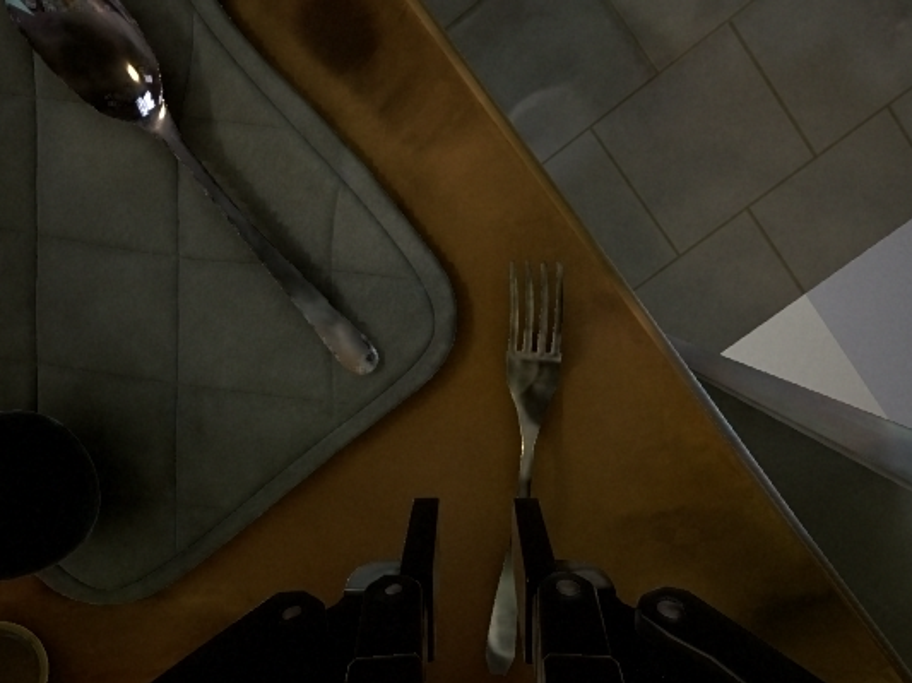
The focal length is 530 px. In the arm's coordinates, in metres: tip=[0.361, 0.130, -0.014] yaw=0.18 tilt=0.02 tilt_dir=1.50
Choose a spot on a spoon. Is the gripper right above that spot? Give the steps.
Spoon: at (94, 55)
Spot straight below the gripper: (474, 445)
Error right in the image ≈ -0.134 m
Error up in the image ≈ 0.148 m
Image right, in the arm's axes = (cos(yaw), sin(yaw)) = (cos(0.18), sin(0.18)) = (0.984, 0.179)
Image up, in the arm's axes = (-sin(yaw), cos(yaw)) = (-0.179, 0.984)
Move = error right × image right + error up × image up = -0.134 × (0.984, 0.179) + 0.148 × (-0.179, 0.984) = (-0.158, 0.122) m
Target = tip + move = (0.361, 0.130) + (-0.158, 0.122) = (0.203, 0.252) m
Length of the move = √((-0.158)² + 0.122²) = 0.200 m
Lined up (within 0.02 m)? 0.200 ≥ 0.02, so no
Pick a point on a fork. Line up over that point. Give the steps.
Fork: at (539, 382)
Spot straight below the gripper: (474, 445)
Error right in the image ≈ 0.026 m
Error up in the image ≈ 0.028 m
Image right, in the arm's axes = (cos(yaw), sin(yaw)) = (cos(0.18), sin(0.18)) = (0.984, 0.179)
Image up, in the arm's axes = (-sin(yaw), cos(yaw)) = (-0.179, 0.984)
Move = error right × image right + error up × image up = 0.026 × (0.984, 0.179) + 0.028 × (-0.179, 0.984) = (0.021, 0.032) m
Target = tip + move = (0.361, 0.130) + (0.021, 0.032) = (0.382, 0.162) m
Length of the move = √(0.021² + 0.032²) = 0.038 m
Lined up to begin with (within 0.02 m)? 0.038 ≥ 0.02, so no
